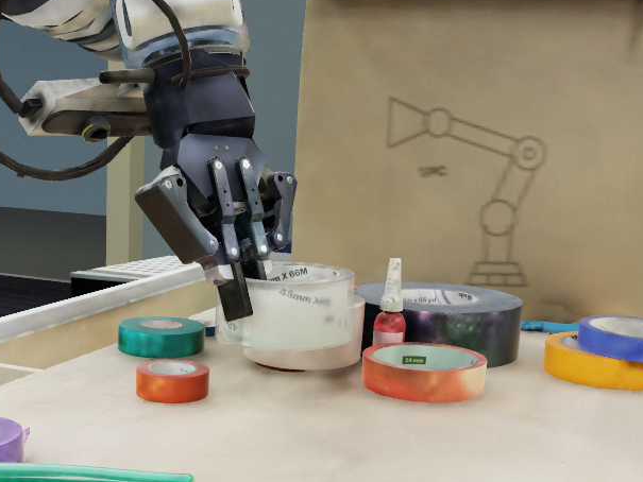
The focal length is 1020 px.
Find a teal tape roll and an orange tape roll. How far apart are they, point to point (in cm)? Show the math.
Teal tape roll: at (151, 341), depth ≈ 82.9 cm
Orange tape roll: at (574, 362), depth ≈ 80.4 cm
Difference in the image plane ≈ 33.7 cm
Depth difference = 82.9 - 80.4 = 2.5 cm
Total distance = sqrt(difference in the image plane^2 + depth difference^2) = sqrt(33.7^2 + 2.5^2) = 33.8 cm
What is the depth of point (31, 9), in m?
0.690
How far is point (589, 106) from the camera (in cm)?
96.1
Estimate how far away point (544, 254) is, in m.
1.006
